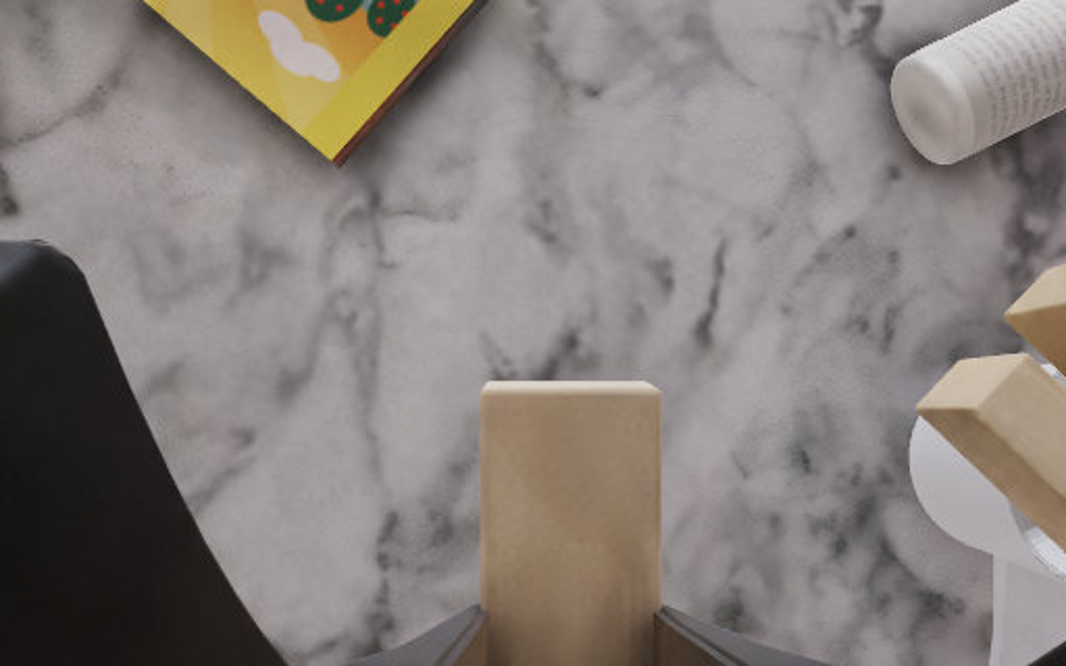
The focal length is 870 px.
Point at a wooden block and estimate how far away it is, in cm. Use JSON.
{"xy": [544, 458], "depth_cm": 11.8}
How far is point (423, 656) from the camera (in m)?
0.080
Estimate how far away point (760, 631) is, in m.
0.218
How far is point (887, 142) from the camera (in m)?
0.229
